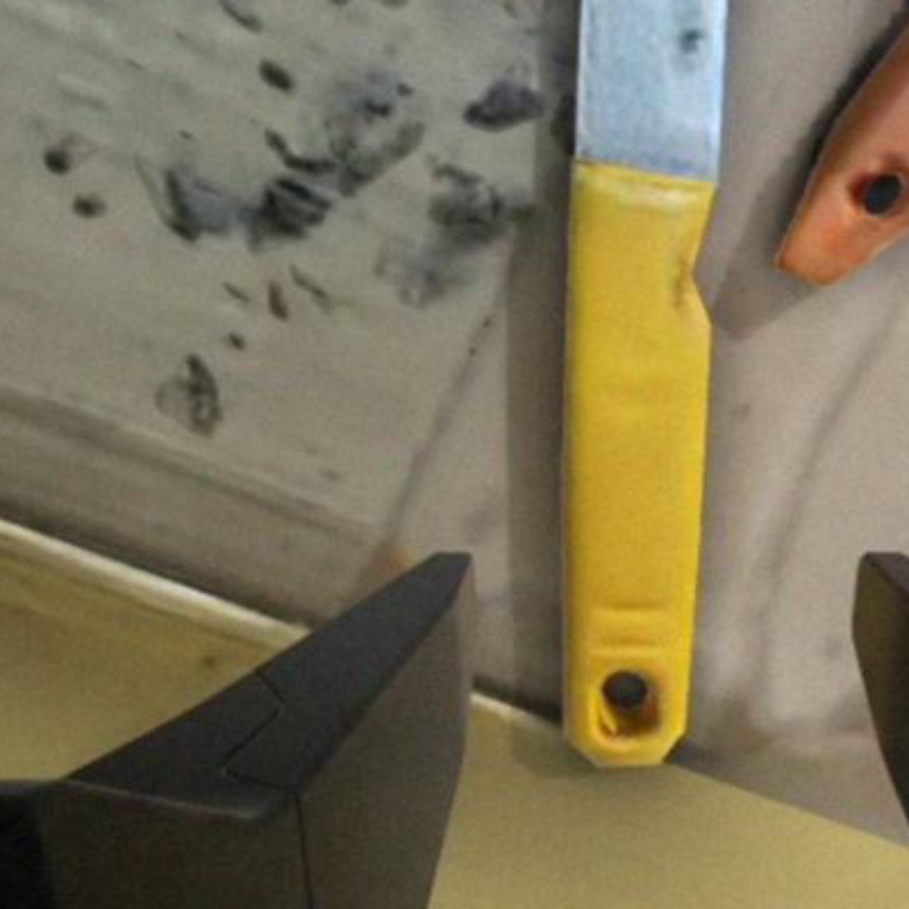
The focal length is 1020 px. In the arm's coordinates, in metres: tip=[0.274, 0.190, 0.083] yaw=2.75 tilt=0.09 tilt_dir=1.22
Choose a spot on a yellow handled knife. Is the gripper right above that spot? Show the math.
Yellow handled knife: pixel (660, 430)
Where the gripper would land: (638, 402)
Error right in the picture ≈ 0.004 m
Error up in the picture ≈ -0.005 m
Picture right, in the arm's axes = (cos(yaw), sin(yaw)) = (cos(2.75), sin(2.75)) = (-0.924, 0.382)
Picture up, in the arm's axes = (-sin(yaw), cos(yaw)) = (-0.382, -0.924)
Move = error right · picture right + error up · picture up = 0.004 · (-0.924, 0.382) + (-0.005) · (-0.382, -0.924) = (-0.002, 0.006) m
New position = tip + move = (0.274, 0.190) + (-0.002, 0.006) = (0.272, 0.196) m
Length of the move = √((-0.002)² + 0.006²) = 0.006 m
Lined up (within 0.02 m)? 0.006 < 0.02, so yes
